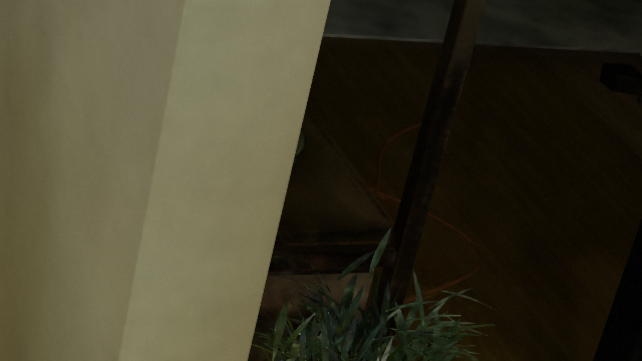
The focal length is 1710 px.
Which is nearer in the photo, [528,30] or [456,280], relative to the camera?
[456,280]

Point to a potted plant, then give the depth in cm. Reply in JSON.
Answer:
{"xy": [328, 340], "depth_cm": 169.4}

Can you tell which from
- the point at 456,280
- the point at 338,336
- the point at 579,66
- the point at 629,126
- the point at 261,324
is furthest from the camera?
the point at 579,66

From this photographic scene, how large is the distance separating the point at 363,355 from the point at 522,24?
2.122 meters

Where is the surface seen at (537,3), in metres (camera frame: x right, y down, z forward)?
(0.487, -0.399, 3.853)

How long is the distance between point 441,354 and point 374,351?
0.087 metres

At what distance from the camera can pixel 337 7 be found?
3.585 metres

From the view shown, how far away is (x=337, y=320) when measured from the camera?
5.729ft

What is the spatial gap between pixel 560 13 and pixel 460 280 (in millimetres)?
1281

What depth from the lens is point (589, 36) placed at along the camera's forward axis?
3.742 meters

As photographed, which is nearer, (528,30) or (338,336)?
(338,336)

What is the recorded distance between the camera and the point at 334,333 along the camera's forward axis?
1.754 m

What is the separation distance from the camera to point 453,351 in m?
1.749

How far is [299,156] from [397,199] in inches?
35.76

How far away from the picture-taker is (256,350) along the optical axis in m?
1.976

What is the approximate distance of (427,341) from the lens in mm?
1733

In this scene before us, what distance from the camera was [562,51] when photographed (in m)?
3.654

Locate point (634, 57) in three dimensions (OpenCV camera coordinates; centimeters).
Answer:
(68.0, -26.7, 371.1)
